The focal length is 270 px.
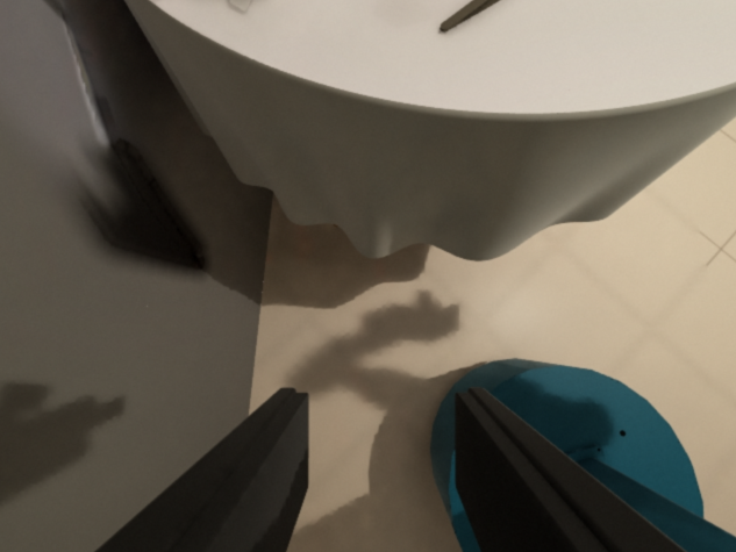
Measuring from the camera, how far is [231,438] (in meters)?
0.043

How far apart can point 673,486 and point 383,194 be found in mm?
901

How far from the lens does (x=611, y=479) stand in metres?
0.493

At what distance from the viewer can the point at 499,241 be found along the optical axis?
42.0 centimetres

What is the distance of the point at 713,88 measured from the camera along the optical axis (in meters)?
0.213

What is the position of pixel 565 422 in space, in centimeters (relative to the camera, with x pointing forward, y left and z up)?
(60.3, -46.2, -34.0)

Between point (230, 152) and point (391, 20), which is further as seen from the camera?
point (230, 152)

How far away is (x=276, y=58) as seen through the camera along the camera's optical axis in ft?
0.775

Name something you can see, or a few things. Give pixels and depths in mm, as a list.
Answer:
- dark olive-grey tweezers (459,18): 232 mm

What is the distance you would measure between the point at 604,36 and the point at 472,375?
76.5 centimetres

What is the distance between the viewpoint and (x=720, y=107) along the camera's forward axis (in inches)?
9.72

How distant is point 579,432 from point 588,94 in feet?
2.316

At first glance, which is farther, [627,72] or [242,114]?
[242,114]

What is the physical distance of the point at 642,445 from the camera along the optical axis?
585 millimetres

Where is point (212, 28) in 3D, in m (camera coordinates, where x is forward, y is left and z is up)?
(0.246, 0.130, 0.210)

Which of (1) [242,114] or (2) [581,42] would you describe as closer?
(2) [581,42]

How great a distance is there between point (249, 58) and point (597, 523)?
318mm

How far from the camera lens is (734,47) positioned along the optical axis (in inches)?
8.71
